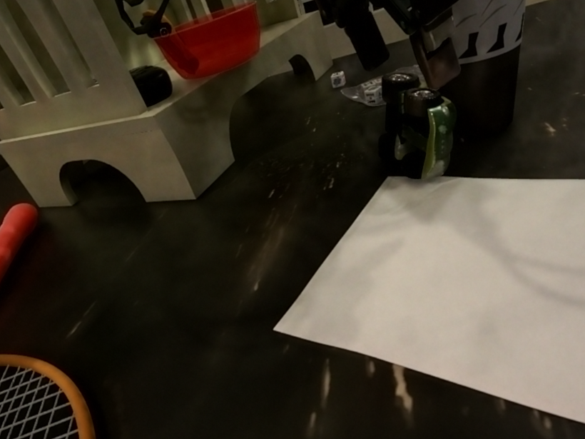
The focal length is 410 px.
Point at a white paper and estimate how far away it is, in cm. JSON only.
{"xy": [429, 252], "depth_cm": 24.2}
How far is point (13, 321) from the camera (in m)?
0.318
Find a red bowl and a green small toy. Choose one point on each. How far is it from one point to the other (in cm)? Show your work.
Red bowl: pixel (235, 36), depth ≈ 41.2 cm
Green small toy: pixel (408, 98), depth ≈ 28.2 cm
Difference in the image plane ≈ 17.7 cm
Depth difference = 41.2 − 28.2 = 13.0 cm
Distance = √(difference in the image plane² + depth difference²) = √(17.7² + 13.0²) = 22.0 cm
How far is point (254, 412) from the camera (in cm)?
19.0
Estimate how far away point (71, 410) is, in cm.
22.5
